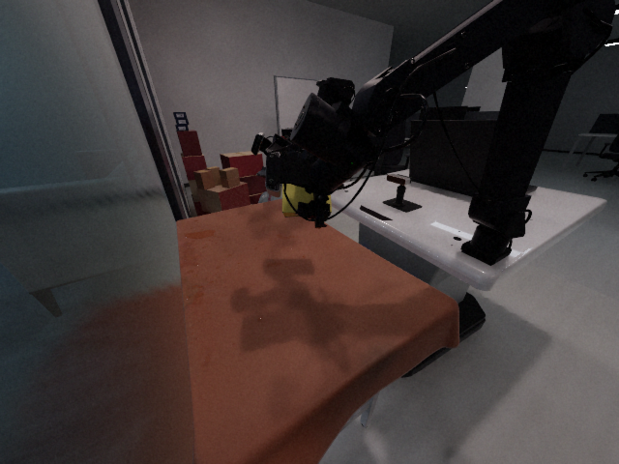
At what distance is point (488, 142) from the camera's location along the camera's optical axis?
25.74 inches

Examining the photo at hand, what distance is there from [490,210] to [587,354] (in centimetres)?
134.3

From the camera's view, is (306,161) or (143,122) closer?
(306,161)

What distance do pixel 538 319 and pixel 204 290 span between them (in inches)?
68.85

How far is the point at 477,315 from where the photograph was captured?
1.05m

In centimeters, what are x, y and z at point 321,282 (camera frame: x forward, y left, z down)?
(45.6, -2.7, 11.3)

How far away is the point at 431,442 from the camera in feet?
2.40

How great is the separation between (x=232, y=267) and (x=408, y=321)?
40.0cm

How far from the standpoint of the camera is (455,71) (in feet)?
0.85

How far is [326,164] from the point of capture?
1.011 feet

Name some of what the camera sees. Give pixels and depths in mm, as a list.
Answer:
- stacked carton (194, 148): 1927 mm

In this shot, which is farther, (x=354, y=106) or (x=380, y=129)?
(x=354, y=106)

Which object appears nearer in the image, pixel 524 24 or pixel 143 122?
pixel 524 24

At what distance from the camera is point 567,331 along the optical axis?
111.3cm

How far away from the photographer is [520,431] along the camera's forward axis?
756 millimetres

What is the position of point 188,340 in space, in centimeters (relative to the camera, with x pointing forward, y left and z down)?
(33.7, 19.9, 17.9)

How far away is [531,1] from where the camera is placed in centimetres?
23.9

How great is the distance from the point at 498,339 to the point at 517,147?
121.0 centimetres
